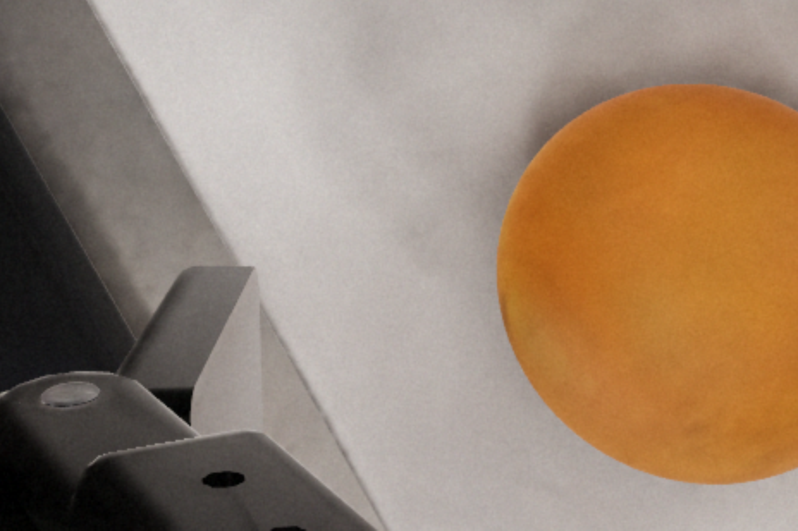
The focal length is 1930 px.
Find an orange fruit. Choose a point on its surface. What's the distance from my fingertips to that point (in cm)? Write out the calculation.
Where the fingertips would meet: at (596, 345), depth ≈ 18.9 cm
Orange fruit: at (707, 279), depth ≈ 17.9 cm
Ahead = object depth - fingertip depth = 17.9 - 18.9 = -1.0 cm
Right of the fingertips ≈ 1.0 cm
Down from the fingertips ≈ -0.8 cm
Total distance = √(ahead² + right² + down²) = √((-1.0)² + 1.0² + (-0.8)²) = 1.6 cm
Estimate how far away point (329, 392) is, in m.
0.23
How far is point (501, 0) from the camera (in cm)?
21.3
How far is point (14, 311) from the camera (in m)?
0.69
